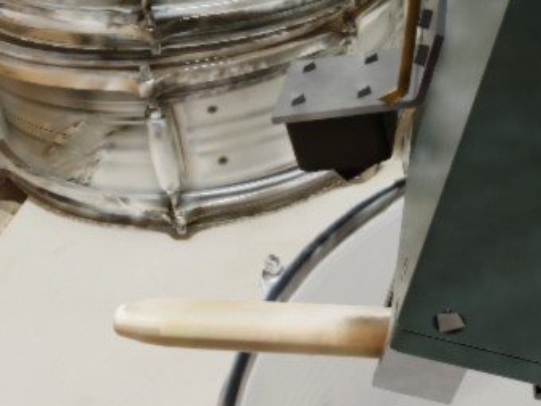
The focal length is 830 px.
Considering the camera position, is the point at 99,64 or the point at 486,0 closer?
the point at 486,0

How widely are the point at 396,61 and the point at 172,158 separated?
38.2 cm

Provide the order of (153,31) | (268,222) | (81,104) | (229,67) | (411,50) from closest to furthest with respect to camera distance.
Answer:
(411,50) < (153,31) < (229,67) < (81,104) < (268,222)

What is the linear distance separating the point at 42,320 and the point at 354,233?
27.6 centimetres

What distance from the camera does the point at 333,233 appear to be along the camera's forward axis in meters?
0.367

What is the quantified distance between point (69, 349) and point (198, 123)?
17.1 cm

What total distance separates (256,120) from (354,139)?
398mm

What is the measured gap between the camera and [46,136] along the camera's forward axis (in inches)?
24.52

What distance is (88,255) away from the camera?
618 mm

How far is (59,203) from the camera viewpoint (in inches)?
26.07

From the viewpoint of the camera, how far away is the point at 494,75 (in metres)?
0.109

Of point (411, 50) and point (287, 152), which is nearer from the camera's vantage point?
point (411, 50)

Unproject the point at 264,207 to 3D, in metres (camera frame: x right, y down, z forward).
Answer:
(-0.004, 0.003, 0.632)

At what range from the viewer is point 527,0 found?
102 millimetres

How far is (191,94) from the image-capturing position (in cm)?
56.8

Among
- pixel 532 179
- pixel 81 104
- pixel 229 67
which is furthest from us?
pixel 81 104

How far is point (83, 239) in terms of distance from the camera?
24.94 inches

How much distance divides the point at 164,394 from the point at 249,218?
0.543 ft

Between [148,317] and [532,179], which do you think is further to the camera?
[148,317]

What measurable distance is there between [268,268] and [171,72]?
22.0 cm

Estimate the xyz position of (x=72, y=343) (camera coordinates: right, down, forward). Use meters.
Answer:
(-0.126, 0.089, 0.550)

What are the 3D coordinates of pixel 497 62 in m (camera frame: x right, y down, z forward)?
(0.030, -0.019, 0.108)

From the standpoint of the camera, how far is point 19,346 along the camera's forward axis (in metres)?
0.554
